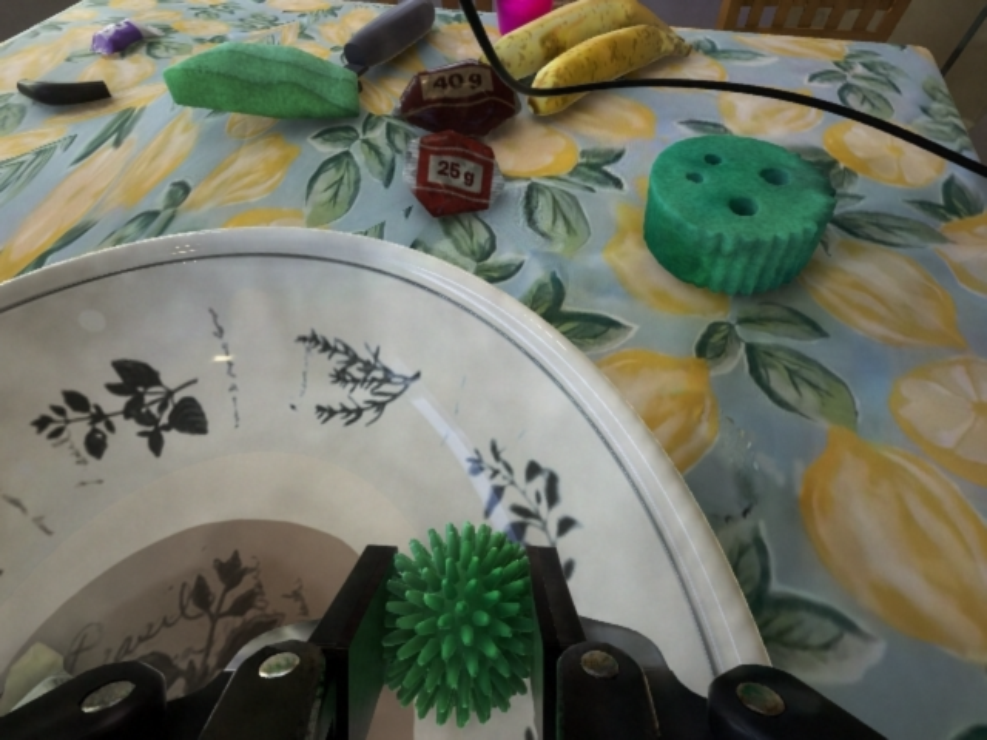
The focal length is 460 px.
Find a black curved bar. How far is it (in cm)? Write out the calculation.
Pixel: (76, 97)
Endpoints: (20, 92), (110, 93)
Apparent size = √((110 - 20)² + (93 - 92)²) = 90 px
Actual size ≈ 7.5 cm
Depth = focal length · actual size / apparent size = 460 · 7.5 / 90 = 38.3 cm
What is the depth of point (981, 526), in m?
0.183
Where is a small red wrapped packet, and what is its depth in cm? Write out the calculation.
Pixel: (468, 176)
Endpoints: (402, 180), (497, 165)
Apparent size = √((497 - 402)² + (180 - 165)²) = 96 px
Actual size ≈ 6.2 cm
Depth = focal length · actual size / apparent size = 460 · 6.2 / 96 = 29.7 cm
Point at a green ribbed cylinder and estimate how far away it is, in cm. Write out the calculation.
Pixel: (737, 211)
Endpoints: (647, 189), (818, 240)
Apparent size = √((818 - 647)² + (240 - 189)²) = 178 px
Actual size ≈ 9.1 cm
Depth = focal length · actual size / apparent size = 460 · 9.1 / 178 = 23.5 cm
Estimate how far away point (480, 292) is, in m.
0.167
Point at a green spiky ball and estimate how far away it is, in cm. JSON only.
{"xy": [464, 605], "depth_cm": 8.4}
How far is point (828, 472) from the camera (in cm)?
19.7
